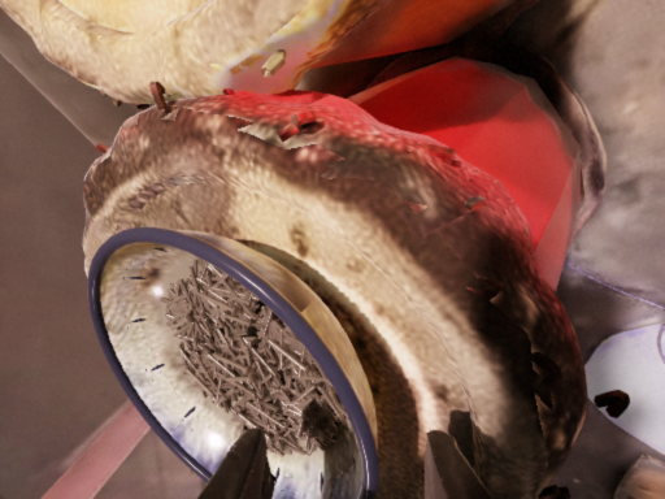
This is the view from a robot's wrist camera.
* **shallower of the spot at pixel [220, 222] and the spot at pixel [501, 364]:** the spot at pixel [501, 364]
* **farther of the spot at pixel [503, 72] and the spot at pixel [429, 422]:** the spot at pixel [503, 72]
* **the spot at pixel [324, 126] depth value:** 9.8 centimetres
